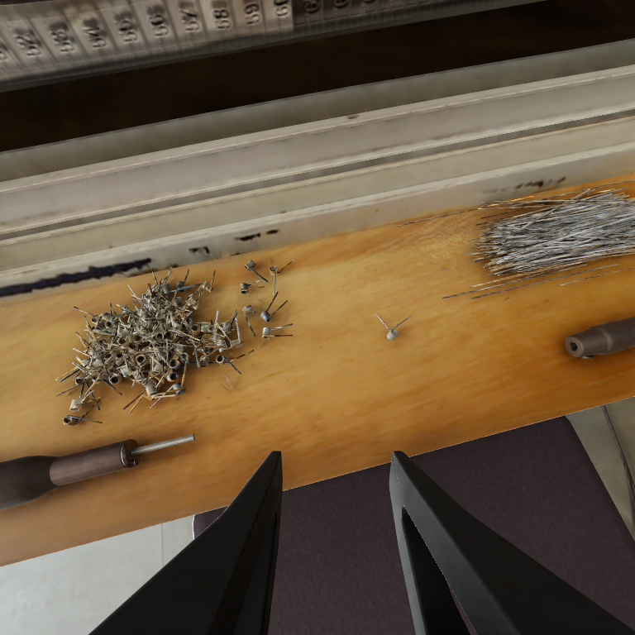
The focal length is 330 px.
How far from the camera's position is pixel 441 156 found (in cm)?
18.2

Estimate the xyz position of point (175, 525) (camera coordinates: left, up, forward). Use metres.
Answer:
(0.309, -0.453, 0.726)

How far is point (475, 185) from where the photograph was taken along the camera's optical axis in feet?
0.592

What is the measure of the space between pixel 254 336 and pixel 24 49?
0.127 m

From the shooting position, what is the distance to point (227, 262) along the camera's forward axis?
0.605 ft

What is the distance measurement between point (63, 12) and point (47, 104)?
205 mm

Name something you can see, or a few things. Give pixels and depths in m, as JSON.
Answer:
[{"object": "cream rail", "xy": [274, 153], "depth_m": 0.162}]

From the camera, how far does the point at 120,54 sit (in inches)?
4.35

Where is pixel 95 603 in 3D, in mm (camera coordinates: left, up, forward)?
(449, -579, 674)

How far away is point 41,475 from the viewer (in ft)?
0.419

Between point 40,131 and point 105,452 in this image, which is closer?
point 105,452

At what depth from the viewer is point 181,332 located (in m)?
0.154

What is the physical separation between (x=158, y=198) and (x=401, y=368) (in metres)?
0.145

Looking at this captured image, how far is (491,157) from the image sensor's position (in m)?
0.195

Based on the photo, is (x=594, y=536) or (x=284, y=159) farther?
(x=594, y=536)

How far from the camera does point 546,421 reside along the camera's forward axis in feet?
1.062

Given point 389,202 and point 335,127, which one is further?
point 389,202

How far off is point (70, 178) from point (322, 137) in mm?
114
